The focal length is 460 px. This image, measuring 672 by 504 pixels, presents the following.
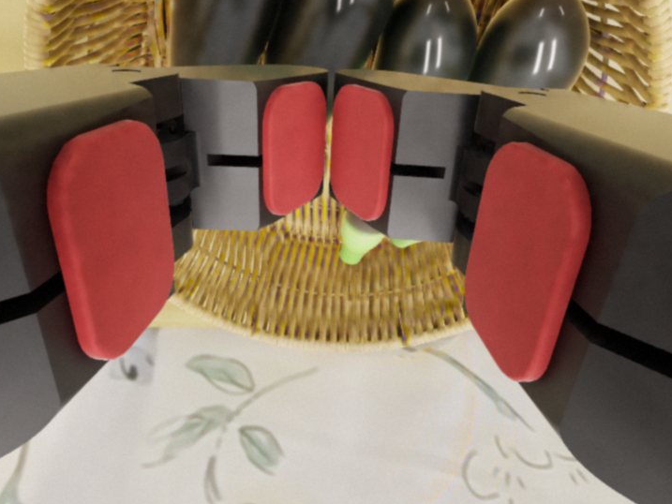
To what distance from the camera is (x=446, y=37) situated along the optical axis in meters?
0.186

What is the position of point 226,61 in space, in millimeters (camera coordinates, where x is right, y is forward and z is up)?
(-47, 197, 81)

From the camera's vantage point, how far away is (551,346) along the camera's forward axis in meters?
0.064

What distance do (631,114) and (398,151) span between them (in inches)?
1.91

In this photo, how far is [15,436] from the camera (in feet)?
0.197

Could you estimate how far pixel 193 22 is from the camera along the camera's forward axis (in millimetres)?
187

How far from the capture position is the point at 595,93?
207 mm

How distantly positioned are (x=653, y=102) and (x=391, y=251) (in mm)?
169

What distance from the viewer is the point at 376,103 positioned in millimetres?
113

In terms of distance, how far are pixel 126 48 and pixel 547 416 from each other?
24.1 cm

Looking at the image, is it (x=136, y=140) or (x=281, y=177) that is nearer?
(x=136, y=140)

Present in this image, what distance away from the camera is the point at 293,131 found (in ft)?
0.400

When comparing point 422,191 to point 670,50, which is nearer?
point 422,191

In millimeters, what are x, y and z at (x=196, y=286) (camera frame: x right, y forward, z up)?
(-80, 266, -20)

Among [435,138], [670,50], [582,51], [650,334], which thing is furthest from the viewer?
[582,51]

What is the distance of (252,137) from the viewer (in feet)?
0.369

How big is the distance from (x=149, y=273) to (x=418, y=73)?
154mm

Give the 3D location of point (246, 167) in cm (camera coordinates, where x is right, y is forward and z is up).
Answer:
(-2.2, 11.6, 2.1)

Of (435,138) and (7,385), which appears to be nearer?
(7,385)

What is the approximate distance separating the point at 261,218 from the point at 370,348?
0.577ft

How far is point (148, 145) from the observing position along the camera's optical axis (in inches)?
2.91

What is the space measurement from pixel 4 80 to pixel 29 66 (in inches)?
4.37

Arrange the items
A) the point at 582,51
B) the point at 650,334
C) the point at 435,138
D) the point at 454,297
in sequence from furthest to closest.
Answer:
the point at 454,297 → the point at 582,51 → the point at 435,138 → the point at 650,334
